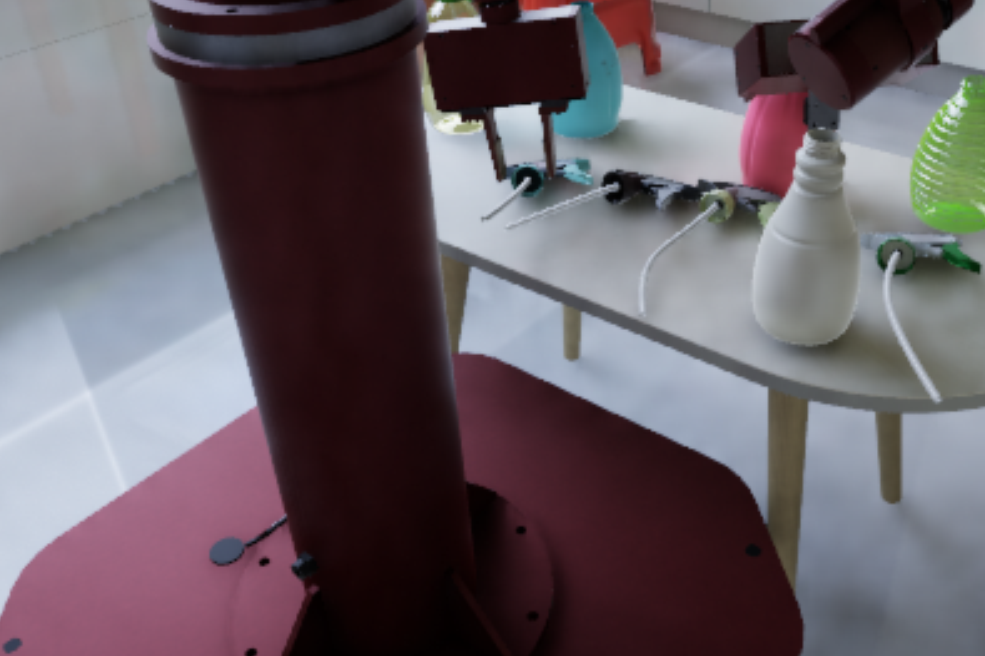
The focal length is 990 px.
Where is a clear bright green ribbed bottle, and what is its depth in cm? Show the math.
Location: (948, 160)
Edge pixels: (962, 87), (962, 234)
Apparent span = 234 - 87 = 147 px
Physical span ≈ 12.9 cm
Depth = focal length * physical span / apparent span = 990 * 12.9 / 147 = 86.9 cm
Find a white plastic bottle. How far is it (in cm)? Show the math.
Location: (824, 273)
Edge pixels: (806, 132), (806, 344)
Apparent span = 344 - 132 = 212 px
Physical span ≈ 16.0 cm
Depth = focal length * physical span / apparent span = 990 * 16.0 / 212 = 74.7 cm
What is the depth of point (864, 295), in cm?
81.4
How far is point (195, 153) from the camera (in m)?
0.528
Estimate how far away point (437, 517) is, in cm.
67.5
